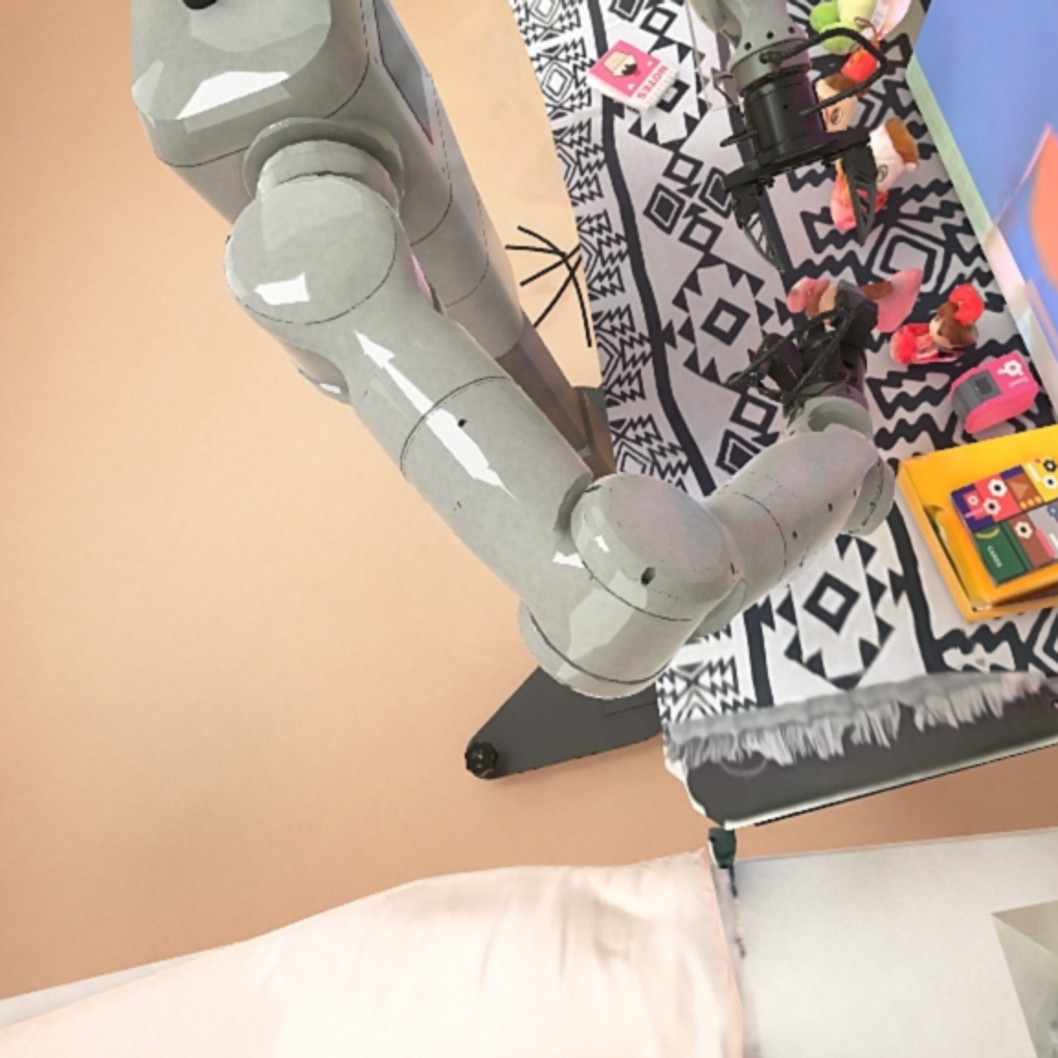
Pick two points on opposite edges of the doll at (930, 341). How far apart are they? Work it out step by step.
True size ≈ 11.6 cm
Opposite edges: (900, 363), (984, 303)
Size in pixels = √((984 − 900)² + (363 − 303)²) = 103 px
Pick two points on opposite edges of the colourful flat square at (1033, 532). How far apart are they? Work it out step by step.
True size ≈ 11.2 cm
Opposite edges: (1008, 468), (1047, 567)
Size in pixels = √((1047 − 1008)² + (567 − 468)²) = 106 px
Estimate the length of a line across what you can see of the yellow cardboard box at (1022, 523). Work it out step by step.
True size ≈ 18.7 cm
Opposite edges: (1003, 437), (1041, 607)
Size in pixels = √((1041 − 1003)² + (607 − 437)²) = 174 px
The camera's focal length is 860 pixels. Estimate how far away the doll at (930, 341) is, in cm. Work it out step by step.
Depth = focal length × true size ÷ size in pixels = 860 × 11.6 ÷ 103 = 96.9 cm
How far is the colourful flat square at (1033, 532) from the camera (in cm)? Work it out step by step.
Depth = focal length × true size ÷ size in pixels = 860 × 11.2 ÷ 106 = 90.9 cm
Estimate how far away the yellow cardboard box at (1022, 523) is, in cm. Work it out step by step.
Depth = focal length × true size ÷ size in pixels = 860 × 18.7 ÷ 174 = 92.4 cm
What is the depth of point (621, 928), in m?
1.173
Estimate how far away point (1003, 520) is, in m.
0.889
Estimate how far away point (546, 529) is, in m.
0.479
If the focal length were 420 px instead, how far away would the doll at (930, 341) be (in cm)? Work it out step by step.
Depth = focal length × true size ÷ size in pixels = 420 × 11.6 ÷ 103 = 47.3 cm
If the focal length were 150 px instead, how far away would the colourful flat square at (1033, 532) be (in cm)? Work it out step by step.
Depth = focal length × true size ÷ size in pixels = 150 × 11.2 ÷ 106 = 15.8 cm
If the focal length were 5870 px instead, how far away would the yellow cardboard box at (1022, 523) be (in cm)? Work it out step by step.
Depth = focal length × true size ÷ size in pixels = 5870 × 18.7 ÷ 174 = 630.9 cm
